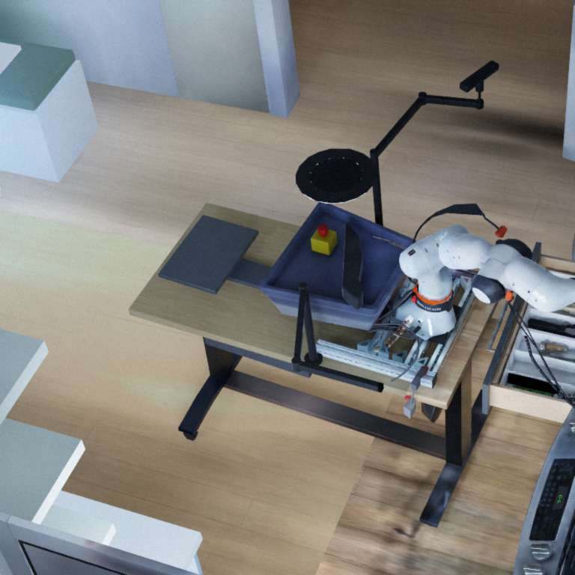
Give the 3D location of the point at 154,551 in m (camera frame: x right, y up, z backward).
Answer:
(-0.387, -0.769, -3.715)

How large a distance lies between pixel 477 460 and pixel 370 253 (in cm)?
102.4

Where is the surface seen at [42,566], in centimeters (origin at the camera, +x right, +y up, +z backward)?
(-49.9, -56.8, -259.4)

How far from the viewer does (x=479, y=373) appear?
519.0cm

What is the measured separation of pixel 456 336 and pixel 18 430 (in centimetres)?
182.7

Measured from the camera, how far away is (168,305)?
15.011ft

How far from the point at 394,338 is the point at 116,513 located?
1102 mm

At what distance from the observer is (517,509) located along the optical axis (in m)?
4.74

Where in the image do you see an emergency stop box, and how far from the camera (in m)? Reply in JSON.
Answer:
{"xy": [320, 242], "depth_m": 4.401}

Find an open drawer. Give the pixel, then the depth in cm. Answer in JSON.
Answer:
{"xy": [507, 397], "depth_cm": 411.0}

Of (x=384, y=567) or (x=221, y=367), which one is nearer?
(x=384, y=567)

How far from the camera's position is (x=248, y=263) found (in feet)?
15.29

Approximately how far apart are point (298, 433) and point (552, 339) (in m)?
1.24

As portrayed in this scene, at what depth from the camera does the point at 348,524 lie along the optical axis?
4769 mm

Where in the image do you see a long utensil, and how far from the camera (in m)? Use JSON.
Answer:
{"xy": [558, 329], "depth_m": 4.287}

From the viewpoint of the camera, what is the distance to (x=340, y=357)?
14.135ft

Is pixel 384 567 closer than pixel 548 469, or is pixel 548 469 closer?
pixel 548 469

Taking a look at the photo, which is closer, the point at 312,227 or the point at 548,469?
the point at 548,469

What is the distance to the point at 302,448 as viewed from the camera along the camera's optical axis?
5029mm

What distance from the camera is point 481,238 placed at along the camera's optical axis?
3828 mm
